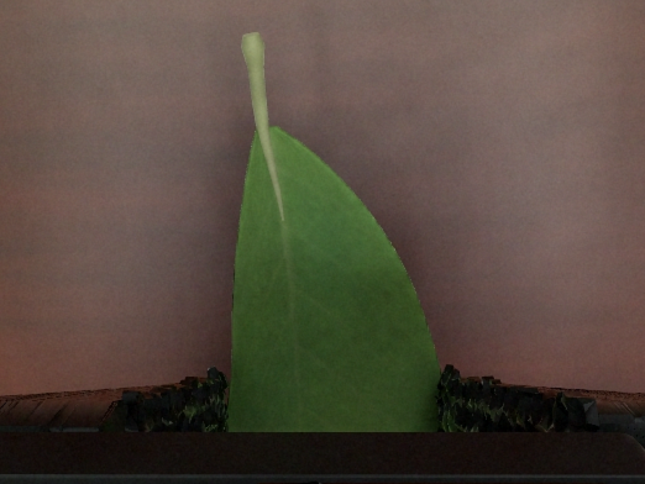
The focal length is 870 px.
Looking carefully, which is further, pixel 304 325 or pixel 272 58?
pixel 272 58

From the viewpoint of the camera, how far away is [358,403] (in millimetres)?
161

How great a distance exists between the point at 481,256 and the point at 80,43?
0.354 ft

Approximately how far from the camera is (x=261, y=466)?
0.074 meters

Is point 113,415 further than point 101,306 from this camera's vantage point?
No

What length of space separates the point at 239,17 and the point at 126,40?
0.087 feet

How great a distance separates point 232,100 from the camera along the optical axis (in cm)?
20.4

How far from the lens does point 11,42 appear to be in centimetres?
20.1

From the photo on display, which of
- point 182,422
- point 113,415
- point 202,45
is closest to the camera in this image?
point 113,415

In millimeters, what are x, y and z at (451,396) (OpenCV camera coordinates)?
(22, 26, 146)

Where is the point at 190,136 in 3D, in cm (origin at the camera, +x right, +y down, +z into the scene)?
(-3.1, -2.5, 20.6)

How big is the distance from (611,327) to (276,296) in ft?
0.335

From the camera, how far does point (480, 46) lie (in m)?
0.202

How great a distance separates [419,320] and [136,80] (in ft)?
0.303

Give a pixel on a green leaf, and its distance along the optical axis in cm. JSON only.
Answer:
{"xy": [356, 348], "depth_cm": 15.8}

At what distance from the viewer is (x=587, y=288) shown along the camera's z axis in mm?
215

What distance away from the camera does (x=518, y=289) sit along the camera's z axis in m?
0.215

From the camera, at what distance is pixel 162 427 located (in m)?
0.100
